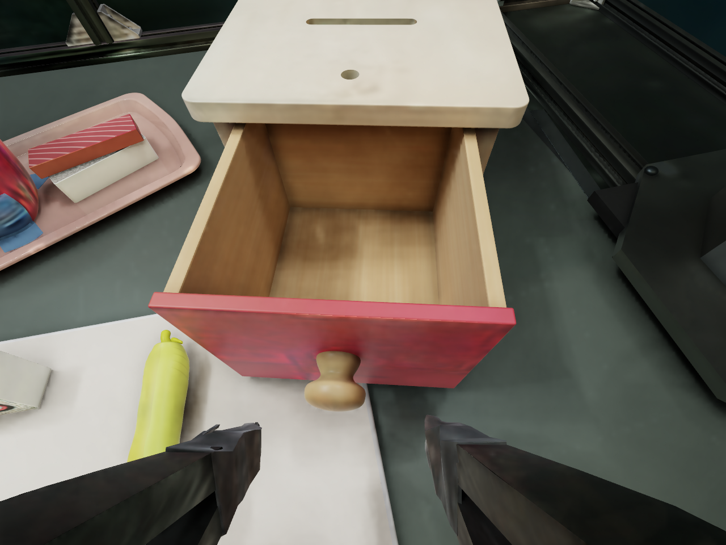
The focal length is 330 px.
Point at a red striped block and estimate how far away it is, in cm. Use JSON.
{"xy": [128, 131], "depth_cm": 25.6}
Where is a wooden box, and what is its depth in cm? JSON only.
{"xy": [317, 209], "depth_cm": 23.6}
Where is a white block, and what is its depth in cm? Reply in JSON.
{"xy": [91, 177], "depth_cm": 25.9}
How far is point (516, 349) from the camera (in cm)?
19.5
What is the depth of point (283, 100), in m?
0.142
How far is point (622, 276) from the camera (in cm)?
21.9
